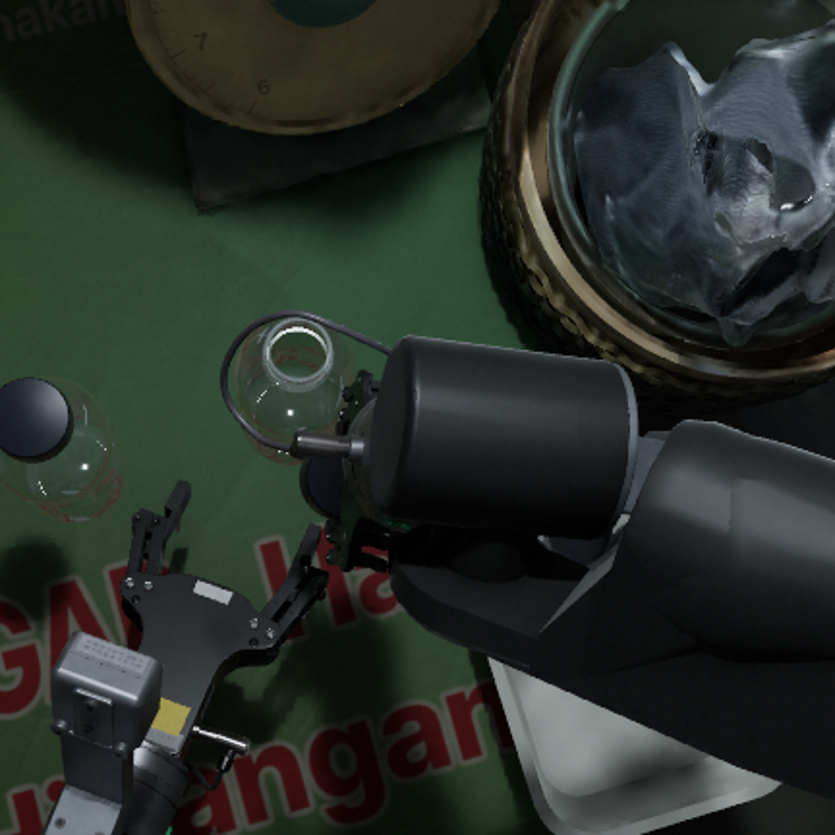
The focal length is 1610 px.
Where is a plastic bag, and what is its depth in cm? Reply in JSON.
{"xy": [781, 140], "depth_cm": 76.5}
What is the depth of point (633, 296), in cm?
89.1
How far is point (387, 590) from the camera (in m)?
0.992
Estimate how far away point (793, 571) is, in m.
0.454
